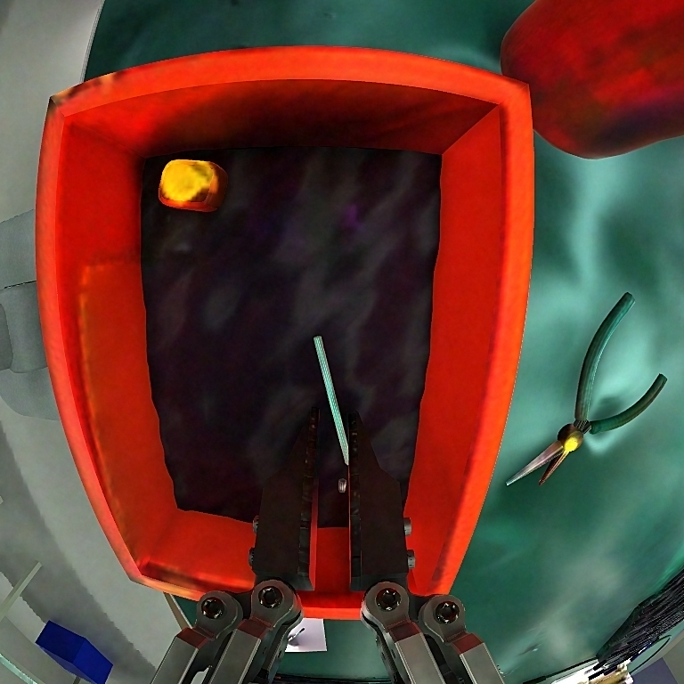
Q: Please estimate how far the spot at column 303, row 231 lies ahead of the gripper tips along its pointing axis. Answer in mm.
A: Moving straight along its axis, the tool tip reaches the level of the spot at column 303, row 231 after 28 mm.
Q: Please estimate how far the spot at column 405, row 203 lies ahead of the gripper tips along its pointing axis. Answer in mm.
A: Moving straight along its axis, the tool tip reaches the level of the spot at column 405, row 203 after 32 mm.
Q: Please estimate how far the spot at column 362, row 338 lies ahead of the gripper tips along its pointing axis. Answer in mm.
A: Moving straight along its axis, the tool tip reaches the level of the spot at column 362, row 338 after 13 mm.
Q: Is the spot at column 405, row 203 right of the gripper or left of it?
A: The lateral correction needed for the spot at column 405, row 203 is to the right.
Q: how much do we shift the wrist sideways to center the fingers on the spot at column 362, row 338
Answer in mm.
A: Relative to the jaws, the side-to-side position of the spot at column 362, row 338 is 10 mm right.
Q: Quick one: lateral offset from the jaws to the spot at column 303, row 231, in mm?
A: The left/right gap between the gripper fingers and the spot at column 303, row 231 measures 10 mm left.
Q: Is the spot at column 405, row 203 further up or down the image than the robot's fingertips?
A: In the image, the spot at column 405, row 203 appears further up.
